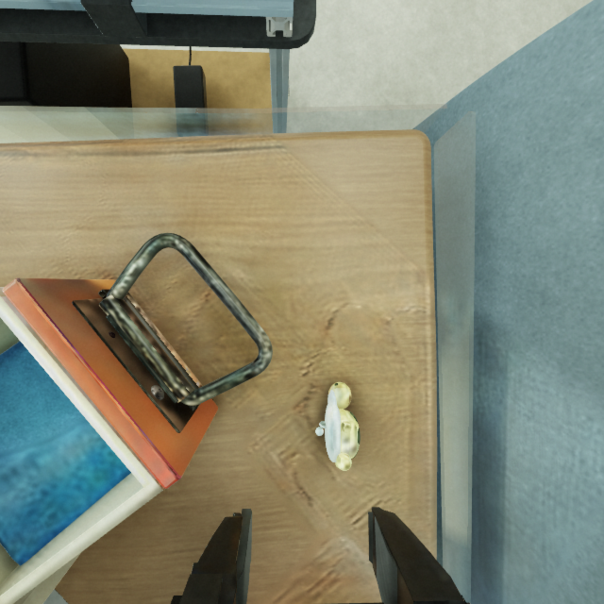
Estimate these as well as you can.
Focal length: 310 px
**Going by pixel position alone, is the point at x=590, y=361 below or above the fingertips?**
above

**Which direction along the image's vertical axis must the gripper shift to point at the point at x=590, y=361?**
up

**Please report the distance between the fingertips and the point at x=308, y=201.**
roughly 0.190 m

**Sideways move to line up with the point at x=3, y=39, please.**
0.229 m to the left

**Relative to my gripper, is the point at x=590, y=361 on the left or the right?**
right

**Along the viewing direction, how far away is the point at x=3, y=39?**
roughly 0.239 m

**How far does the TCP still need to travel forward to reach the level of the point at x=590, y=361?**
roughly 0.064 m

